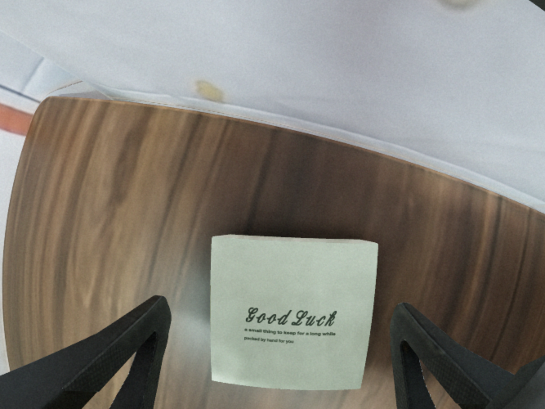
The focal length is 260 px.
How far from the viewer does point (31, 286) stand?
16.7cm

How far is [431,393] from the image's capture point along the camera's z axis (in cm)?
13.2

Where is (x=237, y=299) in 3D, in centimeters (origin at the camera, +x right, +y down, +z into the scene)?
(-1.6, 4.4, 11.6)

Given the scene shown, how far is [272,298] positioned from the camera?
4.52 inches

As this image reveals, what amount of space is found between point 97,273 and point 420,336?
20.1 cm

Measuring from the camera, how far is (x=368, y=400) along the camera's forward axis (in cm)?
13.7

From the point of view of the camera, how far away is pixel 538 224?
0.436 feet

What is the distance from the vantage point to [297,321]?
0.370 ft

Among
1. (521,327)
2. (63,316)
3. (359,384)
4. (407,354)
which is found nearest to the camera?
(407,354)

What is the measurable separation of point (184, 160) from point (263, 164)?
5.2 cm

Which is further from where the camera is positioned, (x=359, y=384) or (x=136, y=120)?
(x=136, y=120)

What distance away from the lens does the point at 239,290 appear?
11.6cm

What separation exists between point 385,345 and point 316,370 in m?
0.059

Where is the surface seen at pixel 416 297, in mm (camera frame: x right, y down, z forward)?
(90, 59, 141)

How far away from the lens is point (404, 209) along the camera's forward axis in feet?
0.479

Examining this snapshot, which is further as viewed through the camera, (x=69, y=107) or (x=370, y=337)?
(x=69, y=107)

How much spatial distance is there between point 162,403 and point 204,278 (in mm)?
116
